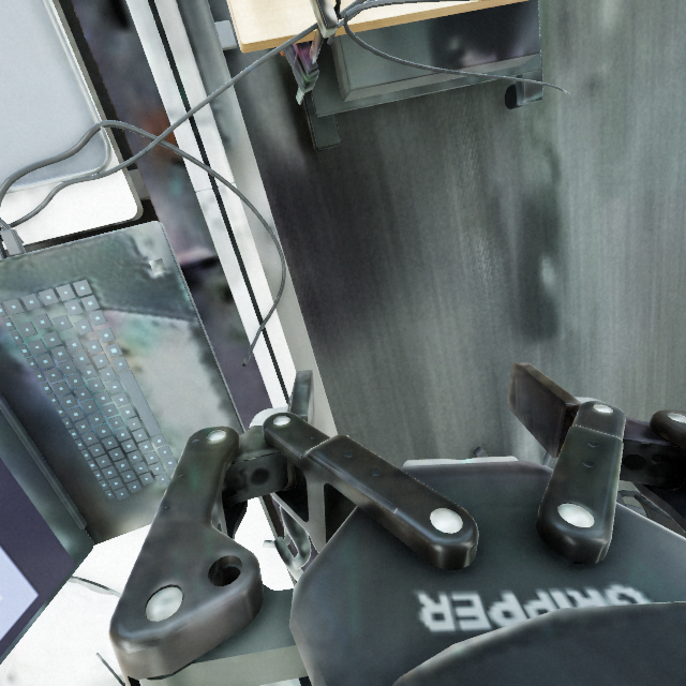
Is the dark grey cable at [23, 173] more distant from the camera than 0.76 m?
No

Please tell me whether the spot at pixel [440, 181] or the spot at pixel [203, 54] is farther from the camera.
The spot at pixel [440, 181]

How long would a straight line from the dark grey cable at [23, 173] to the spot at pixel [422, 223] be? [m]
1.145 m

At what distance from the camera does the spot at pixel [174, 466] appear? [m]
0.522 m

